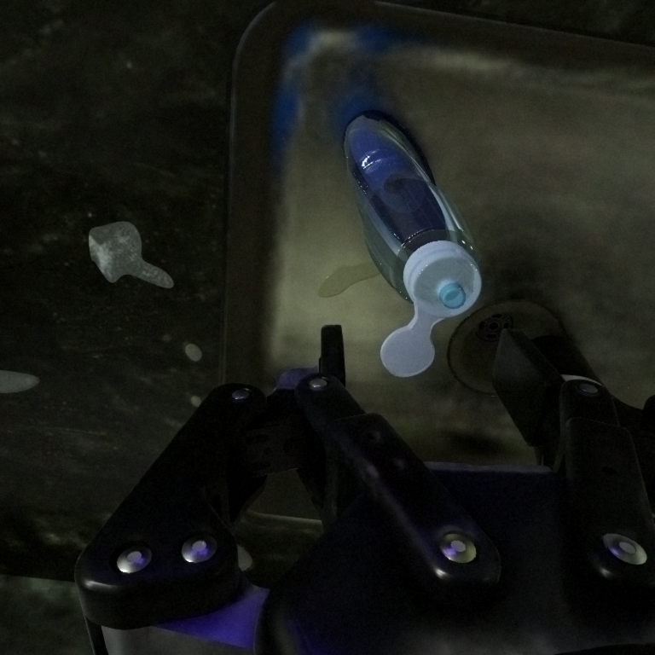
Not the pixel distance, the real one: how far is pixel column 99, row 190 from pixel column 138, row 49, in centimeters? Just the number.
7.9

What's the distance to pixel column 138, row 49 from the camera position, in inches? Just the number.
9.4

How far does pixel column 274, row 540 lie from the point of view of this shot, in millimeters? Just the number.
440

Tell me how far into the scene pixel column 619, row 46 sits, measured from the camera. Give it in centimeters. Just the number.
28.8

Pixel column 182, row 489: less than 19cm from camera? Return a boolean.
true

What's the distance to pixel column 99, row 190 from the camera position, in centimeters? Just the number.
27.6

